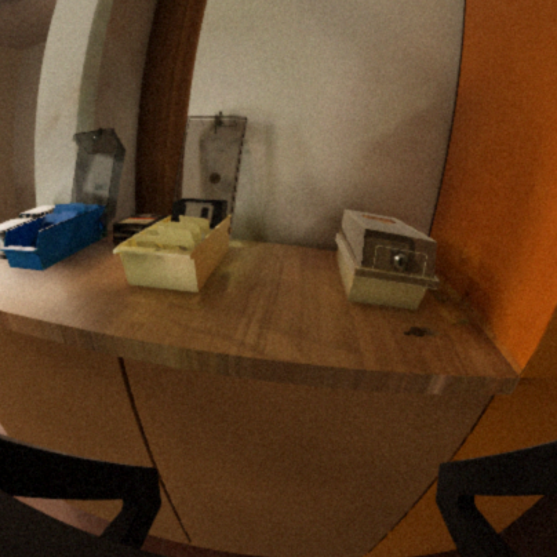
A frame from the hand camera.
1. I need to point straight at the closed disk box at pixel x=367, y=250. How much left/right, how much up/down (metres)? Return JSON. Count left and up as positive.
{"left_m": -0.084, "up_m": 0.177}
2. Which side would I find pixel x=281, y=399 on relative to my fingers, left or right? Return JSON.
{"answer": "left"}
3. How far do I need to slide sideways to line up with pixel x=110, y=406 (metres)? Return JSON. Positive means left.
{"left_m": 0.285}
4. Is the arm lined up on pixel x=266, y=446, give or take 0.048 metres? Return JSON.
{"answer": false}
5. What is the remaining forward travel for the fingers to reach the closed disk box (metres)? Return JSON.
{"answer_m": 0.284}
